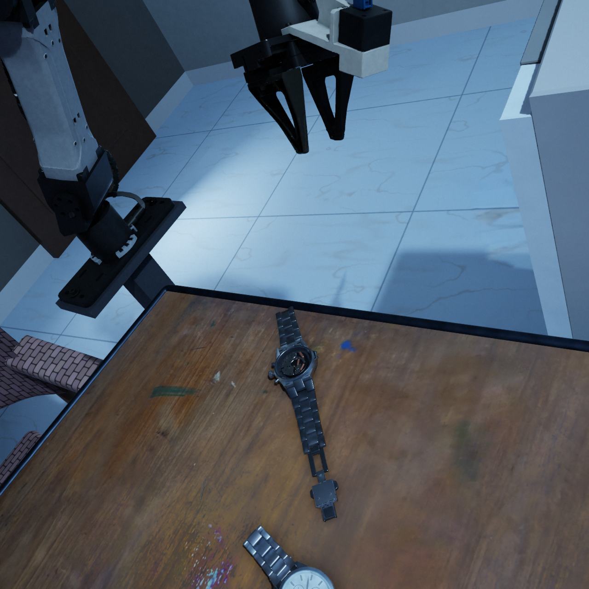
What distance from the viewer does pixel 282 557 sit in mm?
458

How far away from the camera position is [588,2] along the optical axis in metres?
0.408

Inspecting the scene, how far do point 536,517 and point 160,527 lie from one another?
12.38 inches

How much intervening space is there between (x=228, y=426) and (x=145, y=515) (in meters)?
0.108

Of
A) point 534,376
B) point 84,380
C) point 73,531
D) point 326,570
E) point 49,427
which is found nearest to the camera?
point 326,570

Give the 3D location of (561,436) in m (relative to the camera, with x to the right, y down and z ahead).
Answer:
(0.195, 0.104, 0.444)

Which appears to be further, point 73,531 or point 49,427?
point 49,427

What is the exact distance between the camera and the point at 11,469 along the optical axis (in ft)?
4.194

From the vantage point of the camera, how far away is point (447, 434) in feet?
1.585

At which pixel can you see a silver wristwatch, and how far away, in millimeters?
(299, 573), 435 millimeters

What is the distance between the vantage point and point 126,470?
601 mm

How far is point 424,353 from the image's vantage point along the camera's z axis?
54.4cm

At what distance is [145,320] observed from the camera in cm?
75.3

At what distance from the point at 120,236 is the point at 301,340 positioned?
345mm

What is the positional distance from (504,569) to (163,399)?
37.8cm

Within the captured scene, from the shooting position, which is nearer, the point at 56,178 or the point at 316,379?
the point at 316,379

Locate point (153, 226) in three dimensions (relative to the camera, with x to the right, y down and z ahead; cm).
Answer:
(-19.8, -9.6, 85.1)

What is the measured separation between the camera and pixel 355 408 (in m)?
0.536
